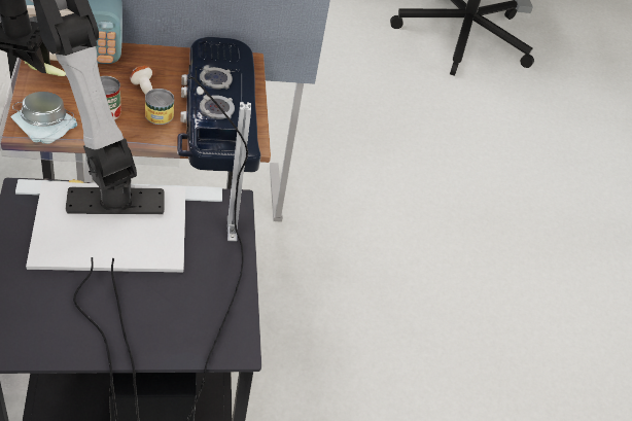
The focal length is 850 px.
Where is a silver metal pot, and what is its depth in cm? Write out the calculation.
Position in the image: (39, 112)
Opposite edges: (25, 121), (60, 98)
Span in pixels = √((60 − 25)² + (121 − 98)²) = 42 px
Actual span ≈ 9.3 cm
Distance = focal length × actual span / span in pixels = 850 × 9.3 / 42 = 188.2 cm
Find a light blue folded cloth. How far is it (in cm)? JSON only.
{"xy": [57, 133], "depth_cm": 191.0}
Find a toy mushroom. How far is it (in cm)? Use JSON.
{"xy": [145, 84], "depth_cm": 205.3}
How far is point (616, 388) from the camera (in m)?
2.561
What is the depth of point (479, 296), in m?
2.714
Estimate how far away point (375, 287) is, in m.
2.661
